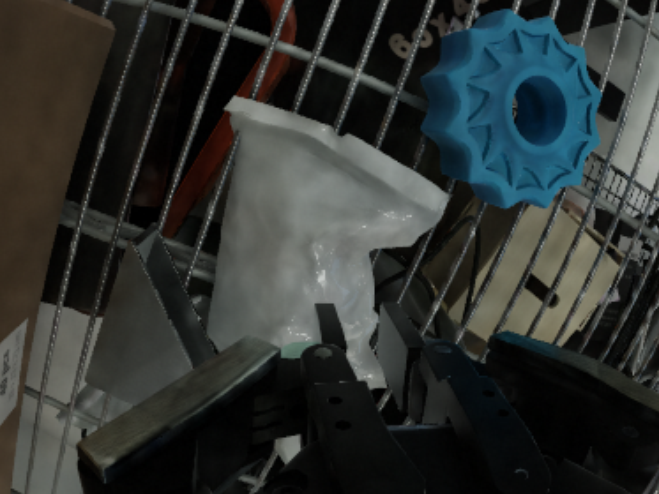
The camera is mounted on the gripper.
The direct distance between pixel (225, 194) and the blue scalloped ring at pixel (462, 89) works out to 239mm.
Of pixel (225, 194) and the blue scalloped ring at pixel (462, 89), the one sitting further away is pixel (225, 194).
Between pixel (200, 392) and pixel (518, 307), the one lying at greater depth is pixel (518, 307).
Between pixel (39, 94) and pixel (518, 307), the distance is 454mm.
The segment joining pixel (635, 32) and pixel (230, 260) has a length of 1113mm.
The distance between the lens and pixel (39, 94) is 147mm.
